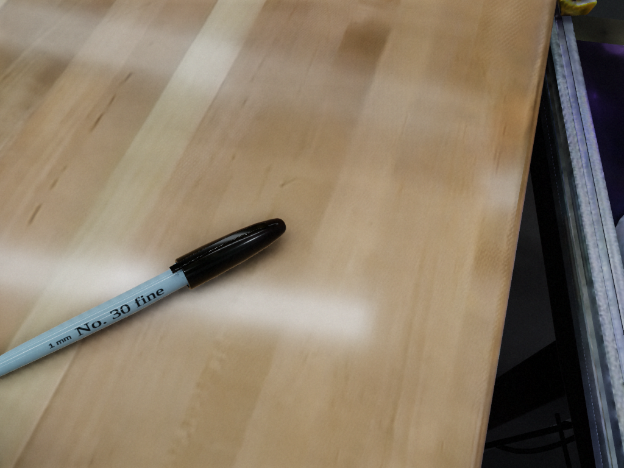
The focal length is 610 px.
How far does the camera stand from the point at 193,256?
267mm

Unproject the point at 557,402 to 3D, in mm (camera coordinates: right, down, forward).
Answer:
(270, 185, 667)

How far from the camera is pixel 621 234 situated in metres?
0.445

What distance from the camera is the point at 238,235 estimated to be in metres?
0.274

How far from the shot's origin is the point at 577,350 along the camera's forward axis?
43.2 centimetres

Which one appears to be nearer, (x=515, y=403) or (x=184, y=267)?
(x=184, y=267)

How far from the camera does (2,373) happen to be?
24.4 cm

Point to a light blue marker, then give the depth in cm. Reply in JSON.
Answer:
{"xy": [97, 322], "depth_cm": 25.4}

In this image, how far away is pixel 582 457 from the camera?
416 mm

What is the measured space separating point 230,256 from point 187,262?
0.019 metres

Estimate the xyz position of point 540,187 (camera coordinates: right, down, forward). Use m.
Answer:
(0.193, -0.039, 0.513)

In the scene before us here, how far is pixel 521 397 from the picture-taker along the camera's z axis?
72.7cm

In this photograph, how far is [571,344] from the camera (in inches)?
17.27

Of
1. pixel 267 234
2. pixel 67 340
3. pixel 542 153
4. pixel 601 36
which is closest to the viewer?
pixel 67 340

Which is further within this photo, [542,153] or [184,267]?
[542,153]

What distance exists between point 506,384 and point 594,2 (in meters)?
0.466

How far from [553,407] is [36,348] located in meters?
0.606

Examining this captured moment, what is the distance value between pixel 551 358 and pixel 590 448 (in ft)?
0.884
